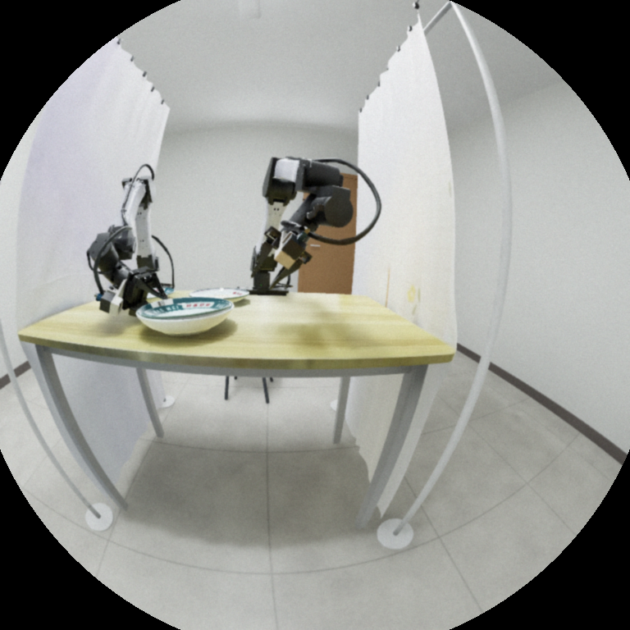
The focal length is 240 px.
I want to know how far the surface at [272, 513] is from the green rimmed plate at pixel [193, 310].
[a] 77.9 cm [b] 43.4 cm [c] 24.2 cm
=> a
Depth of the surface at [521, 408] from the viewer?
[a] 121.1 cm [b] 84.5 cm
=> a
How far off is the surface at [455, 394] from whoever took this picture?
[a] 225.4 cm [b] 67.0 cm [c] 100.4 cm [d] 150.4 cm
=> d
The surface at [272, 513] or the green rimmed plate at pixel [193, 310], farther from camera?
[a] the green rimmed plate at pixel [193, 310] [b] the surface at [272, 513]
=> b
